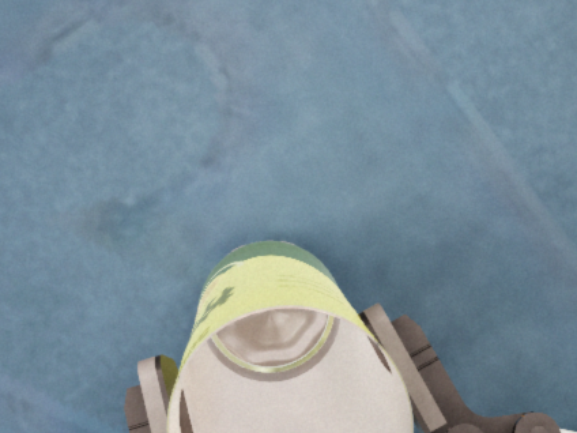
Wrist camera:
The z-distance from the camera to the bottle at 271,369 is nineteen centimetres.
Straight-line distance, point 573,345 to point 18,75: twenty-seven centimetres.
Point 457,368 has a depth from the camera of thirty-six centimetres.
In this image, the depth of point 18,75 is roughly thirty-six centimetres.
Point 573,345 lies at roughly thirty-six centimetres from the camera.
